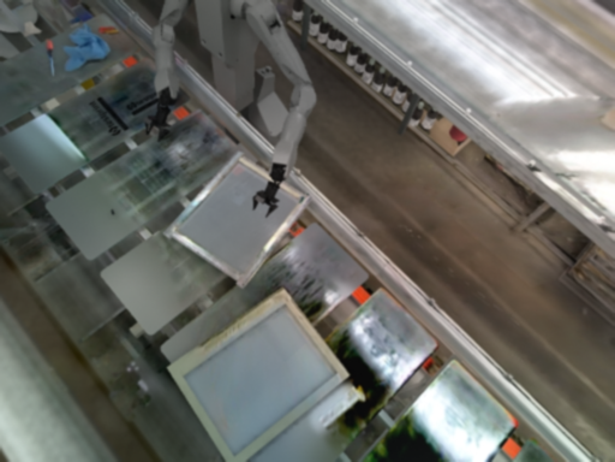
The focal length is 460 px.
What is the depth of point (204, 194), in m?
2.33
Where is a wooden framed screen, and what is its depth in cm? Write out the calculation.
Location: (260, 402)
Edge pixels: (199, 418), (319, 334)
Apparent size = √((319 - 199)² + (418 - 334)²) = 146 px
Actual size ≈ 60.8 cm
Distance from the camera = focal length · actual size / apparent size = 460 · 60.8 / 146 = 191.6 cm
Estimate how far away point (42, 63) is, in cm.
260.4
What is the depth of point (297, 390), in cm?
198.6
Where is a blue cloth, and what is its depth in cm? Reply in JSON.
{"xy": [78, 57], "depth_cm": 260.4}
